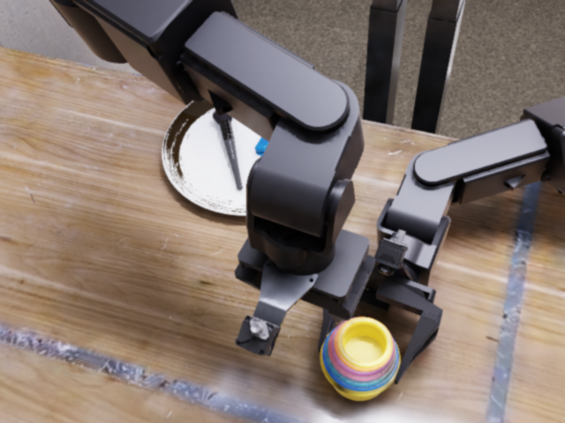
Q1. Of the point at x=298, y=257 and the black makeup brush at x=221, y=120, is the latter farther from the camera?
[A] Yes
[B] No
A1. A

Q2. Tell me how far it is between the black makeup brush at x=221, y=120 and the turquoise toy cup at x=389, y=371.
[A] 9.9 cm
[B] 45.5 cm
[C] 97.4 cm
[D] 21.2 cm
A2. B

Q3. Order the point at x=94, y=177 and the turquoise toy cup at x=389, y=371 by distance to the camera: which is closest?
[A] the turquoise toy cup at x=389, y=371
[B] the point at x=94, y=177
A3. A

Q4. Between the point at x=299, y=33 and the small yellow toy cup at x=362, y=332, which is at greater depth?
[A] the small yellow toy cup at x=362, y=332
[B] the point at x=299, y=33
A4. B

